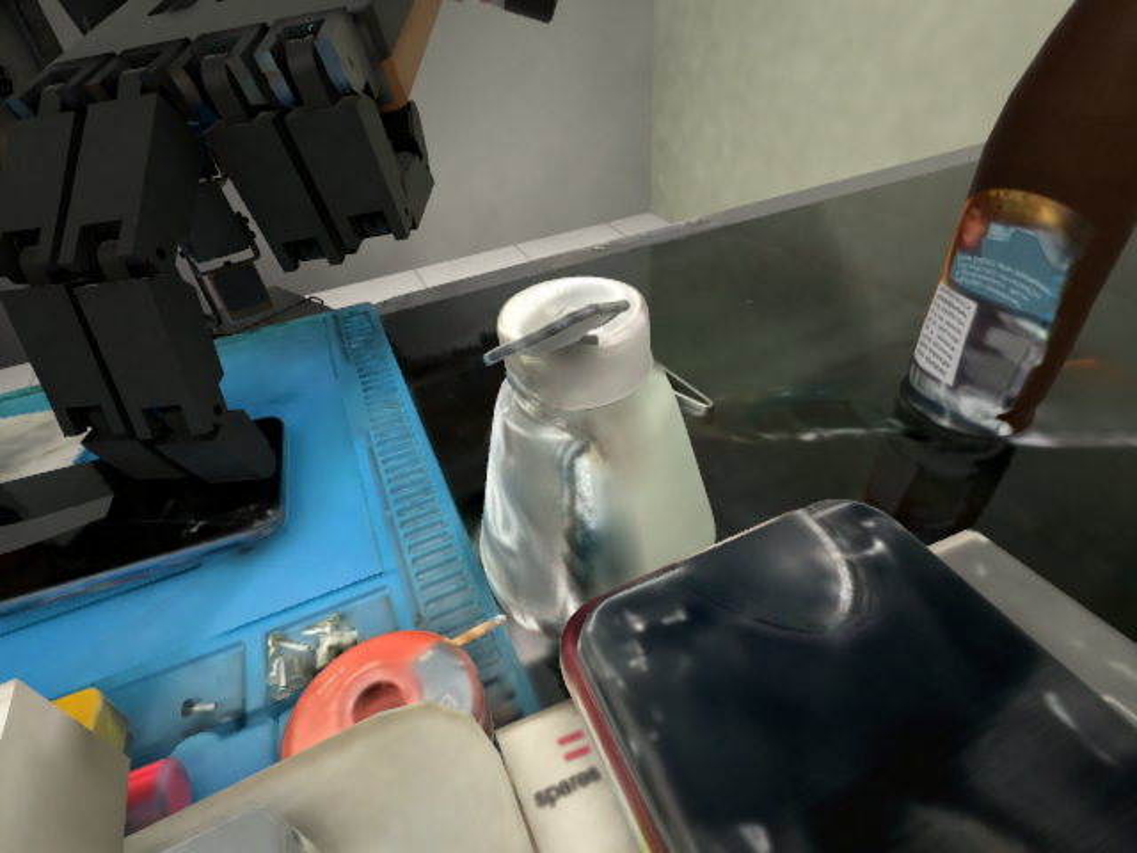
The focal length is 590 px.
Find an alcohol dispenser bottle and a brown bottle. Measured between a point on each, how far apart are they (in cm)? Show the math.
Alcohol dispenser bottle: at (610, 406), depth: about 14.8 cm
Brown bottle: at (1061, 180), depth: about 17.4 cm
Difference across the image: about 15.1 cm
Depth difference = 17.4 - 14.8 = 2.6 cm
Total distance = sqrt(difference across the image^2 + depth difference^2) = sqrt(15.1^2 + 2.6^2) = 15.3 cm
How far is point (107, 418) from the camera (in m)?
0.201
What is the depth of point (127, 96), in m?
0.190
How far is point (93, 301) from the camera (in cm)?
18.0
